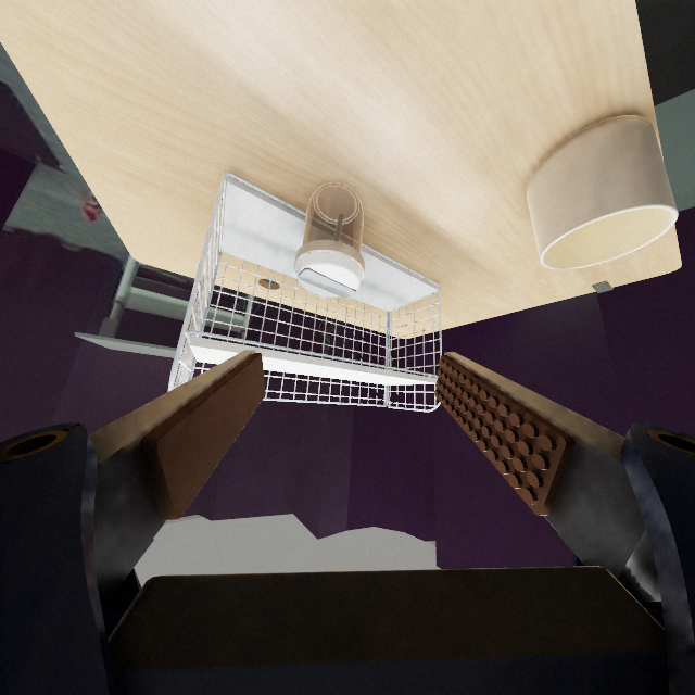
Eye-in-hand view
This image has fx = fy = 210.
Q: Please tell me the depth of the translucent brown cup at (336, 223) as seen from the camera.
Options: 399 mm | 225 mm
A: 225 mm
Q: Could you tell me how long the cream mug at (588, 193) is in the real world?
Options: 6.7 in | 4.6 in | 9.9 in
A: 4.6 in
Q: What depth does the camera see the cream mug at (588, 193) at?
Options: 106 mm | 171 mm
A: 171 mm
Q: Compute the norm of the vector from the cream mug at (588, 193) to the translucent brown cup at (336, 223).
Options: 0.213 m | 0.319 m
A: 0.213 m
